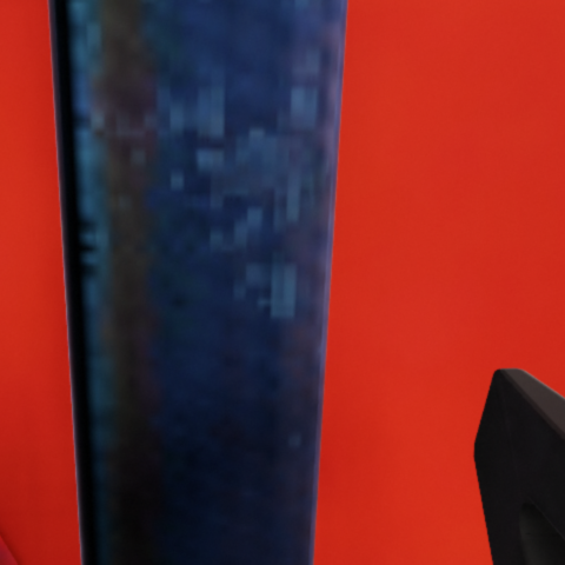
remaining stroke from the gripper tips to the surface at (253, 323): 11 millimeters.
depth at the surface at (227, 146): 102 millimeters.
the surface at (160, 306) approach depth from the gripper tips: 11 millimeters.
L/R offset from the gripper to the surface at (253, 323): 7 millimeters to the right.
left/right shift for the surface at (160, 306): 5 millimeters to the left.
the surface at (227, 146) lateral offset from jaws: 3 millimeters to the right.
